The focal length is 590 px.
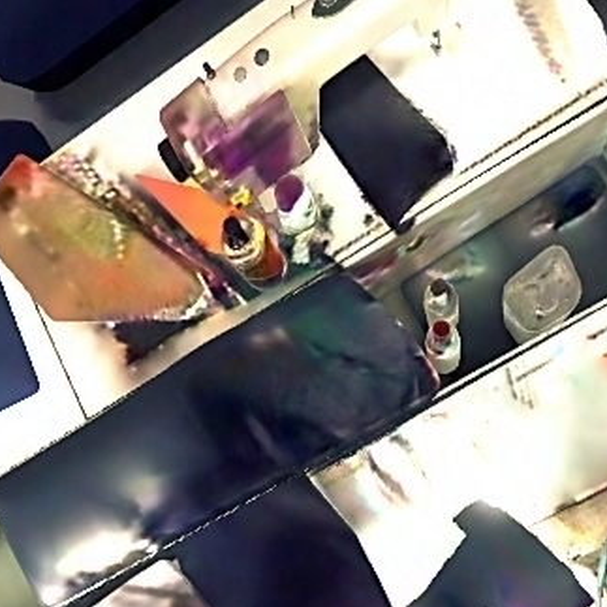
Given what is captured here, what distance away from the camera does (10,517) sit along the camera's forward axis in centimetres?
114.3

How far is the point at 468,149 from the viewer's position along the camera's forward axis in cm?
117.3

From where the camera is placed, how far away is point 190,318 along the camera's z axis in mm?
1214

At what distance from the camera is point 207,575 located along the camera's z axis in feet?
3.349

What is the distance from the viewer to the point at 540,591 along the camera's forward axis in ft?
2.854

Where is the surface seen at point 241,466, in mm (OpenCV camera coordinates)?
(-118, 313, 1068)

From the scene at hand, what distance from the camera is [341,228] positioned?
3.905 ft

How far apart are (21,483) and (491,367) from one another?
0.953 m

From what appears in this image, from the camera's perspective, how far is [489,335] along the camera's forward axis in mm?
1216

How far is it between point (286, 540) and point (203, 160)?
2.159 ft

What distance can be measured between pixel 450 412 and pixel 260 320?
0.392 m

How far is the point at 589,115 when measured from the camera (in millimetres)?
1127

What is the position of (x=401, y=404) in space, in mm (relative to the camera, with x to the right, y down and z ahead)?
(177, 193, 1054)
